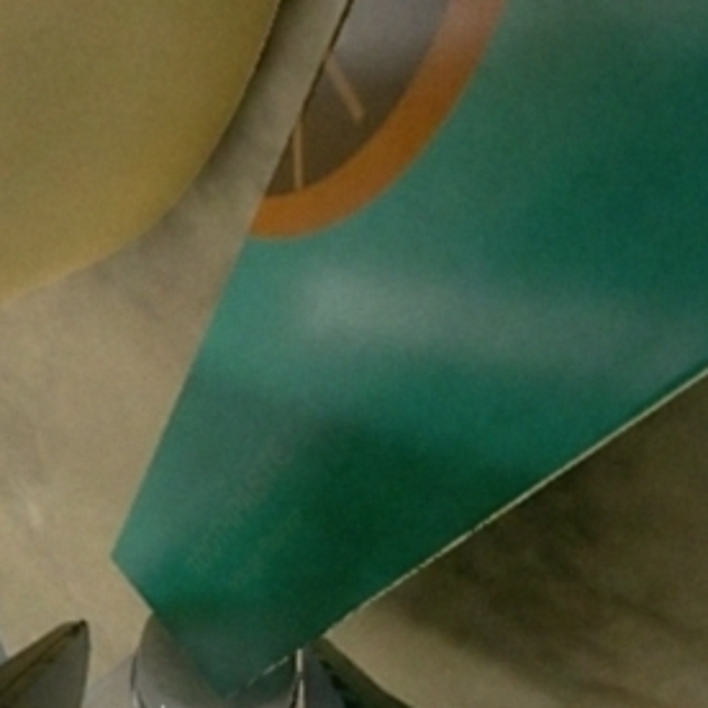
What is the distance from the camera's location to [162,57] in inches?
3.79

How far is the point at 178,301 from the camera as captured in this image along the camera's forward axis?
0.160 meters

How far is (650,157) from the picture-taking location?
0.168 ft

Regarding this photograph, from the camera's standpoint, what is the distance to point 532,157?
0.055m

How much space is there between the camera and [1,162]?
8.1 centimetres

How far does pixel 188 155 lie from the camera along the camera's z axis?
0.121 meters

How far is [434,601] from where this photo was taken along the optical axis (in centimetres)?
14.3

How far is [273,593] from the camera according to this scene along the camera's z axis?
3.60 inches

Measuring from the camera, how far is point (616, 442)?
11.1cm
